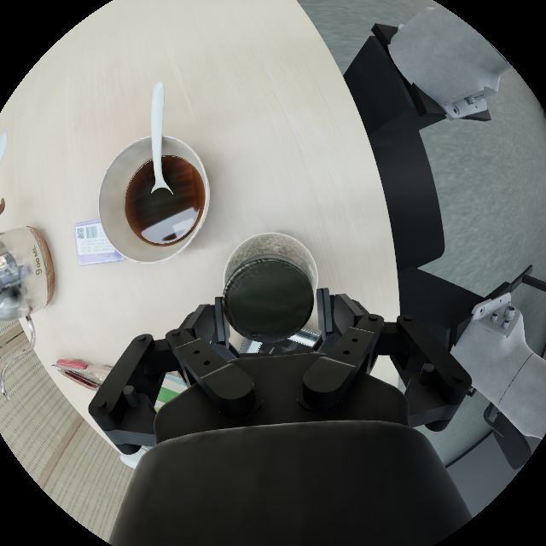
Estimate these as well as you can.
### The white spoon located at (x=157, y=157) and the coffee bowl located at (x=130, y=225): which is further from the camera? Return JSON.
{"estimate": "coffee bowl"}

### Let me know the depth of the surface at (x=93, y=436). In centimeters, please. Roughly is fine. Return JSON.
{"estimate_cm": 59}

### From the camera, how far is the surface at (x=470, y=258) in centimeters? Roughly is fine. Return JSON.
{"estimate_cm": 102}

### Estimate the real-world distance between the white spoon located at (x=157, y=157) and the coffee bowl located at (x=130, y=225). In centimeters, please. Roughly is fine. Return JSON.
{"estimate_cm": 8}

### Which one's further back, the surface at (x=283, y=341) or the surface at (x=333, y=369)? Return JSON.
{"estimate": "surface at (x=283, y=341)"}

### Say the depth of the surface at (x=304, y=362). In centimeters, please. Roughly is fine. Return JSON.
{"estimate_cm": 8}

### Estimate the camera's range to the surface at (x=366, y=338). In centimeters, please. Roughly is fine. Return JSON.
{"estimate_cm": 8}

